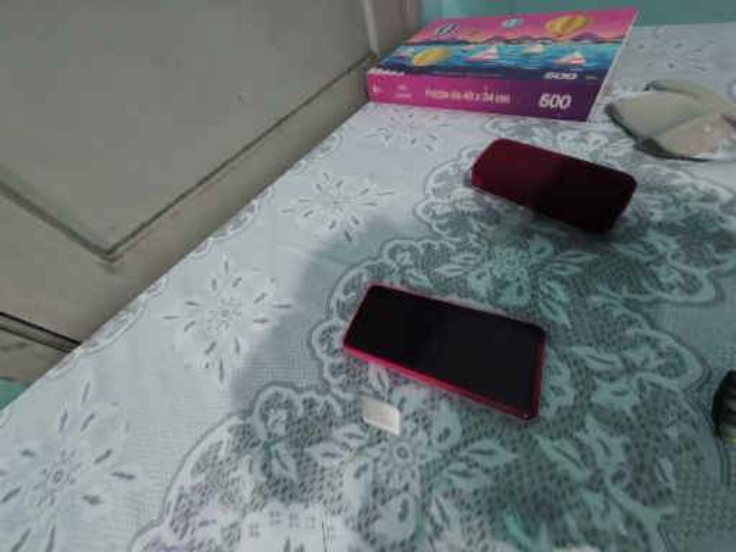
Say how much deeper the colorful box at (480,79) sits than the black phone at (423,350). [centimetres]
19.6
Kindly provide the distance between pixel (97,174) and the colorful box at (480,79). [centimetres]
55.0
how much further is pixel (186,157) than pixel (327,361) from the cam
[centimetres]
12.1
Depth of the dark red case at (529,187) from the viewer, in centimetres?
31.6
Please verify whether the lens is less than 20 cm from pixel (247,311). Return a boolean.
False
